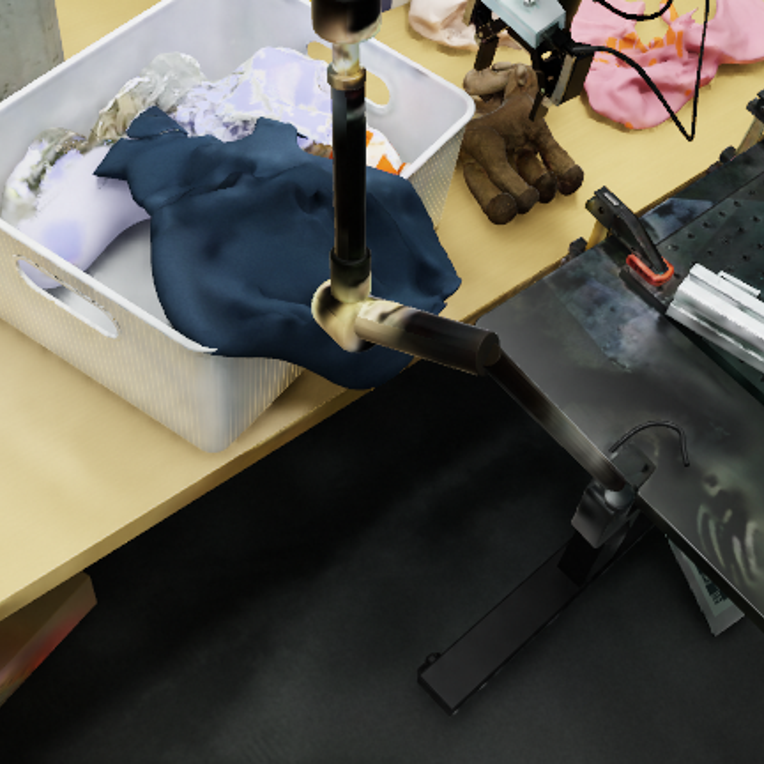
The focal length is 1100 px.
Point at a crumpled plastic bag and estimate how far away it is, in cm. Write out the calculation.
Pixel: (175, 76)
Edge pixels: (96, 135), (194, 60)
Span in the image = √((194 − 96)² + (135 − 60)²) = 123 px
Physical span ≈ 11.5 cm
Depth = focal length × physical span / span in the image = 1100 × 11.5 / 123 = 102.8 cm
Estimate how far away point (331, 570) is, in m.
1.702
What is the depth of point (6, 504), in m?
0.872
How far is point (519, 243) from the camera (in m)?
1.146
